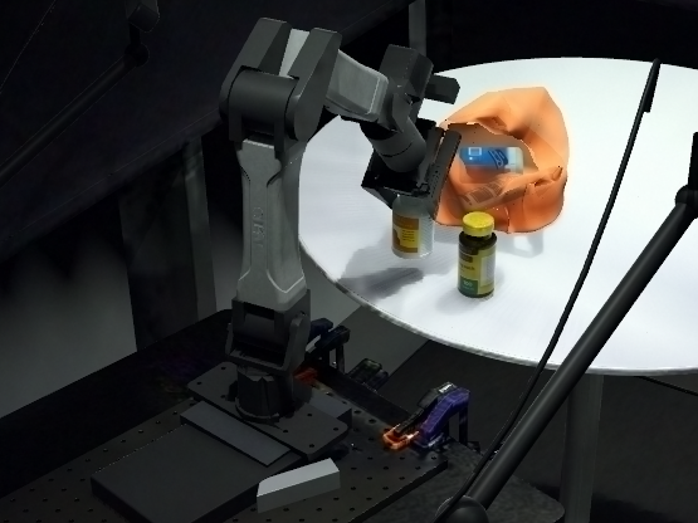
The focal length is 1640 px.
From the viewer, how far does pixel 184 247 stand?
3113mm

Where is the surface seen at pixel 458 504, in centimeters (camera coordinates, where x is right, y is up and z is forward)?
(9.4, -20.9, 140.7)

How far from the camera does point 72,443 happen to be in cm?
191.5

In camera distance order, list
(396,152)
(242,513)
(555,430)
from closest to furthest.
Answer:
(242,513)
(396,152)
(555,430)

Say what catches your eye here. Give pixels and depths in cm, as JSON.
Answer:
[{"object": "medicine bottle", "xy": [477, 249], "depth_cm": 209.6}, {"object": "white pill bottle", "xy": [415, 220], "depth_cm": 212.7}]

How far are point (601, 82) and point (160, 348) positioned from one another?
0.980 meters

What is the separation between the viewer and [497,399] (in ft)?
12.294

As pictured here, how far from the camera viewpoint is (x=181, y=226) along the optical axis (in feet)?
10.143

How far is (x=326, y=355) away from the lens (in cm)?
205.0

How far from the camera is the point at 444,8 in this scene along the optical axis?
12.276 ft

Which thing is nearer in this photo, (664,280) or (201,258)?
(664,280)

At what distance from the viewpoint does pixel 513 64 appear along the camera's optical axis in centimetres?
275.0

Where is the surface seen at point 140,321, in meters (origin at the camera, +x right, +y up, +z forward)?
(-0.421, -0.120, 3.289)

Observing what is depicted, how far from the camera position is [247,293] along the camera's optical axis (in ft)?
5.903

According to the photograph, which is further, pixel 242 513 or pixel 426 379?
pixel 426 379

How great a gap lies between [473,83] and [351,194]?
417 mm

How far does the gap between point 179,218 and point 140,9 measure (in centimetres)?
106.0

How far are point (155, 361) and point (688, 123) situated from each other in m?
0.982
